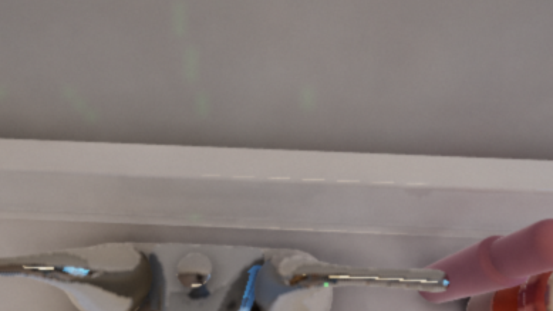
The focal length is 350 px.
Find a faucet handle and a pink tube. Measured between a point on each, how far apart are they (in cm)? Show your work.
Faucet handle: pixel (113, 287), depth ≈ 17.2 cm
Pink tube: pixel (509, 257), depth ≈ 13.2 cm
Difference across the image ≈ 17.1 cm
Depth difference = 17.2 - 13.2 = 4.0 cm
Total distance = √(difference across the image² + depth difference²) = √(17.1² + 4.0²) = 17.6 cm
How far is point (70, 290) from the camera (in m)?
0.159
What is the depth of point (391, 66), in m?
0.140
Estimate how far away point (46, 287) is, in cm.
21.3
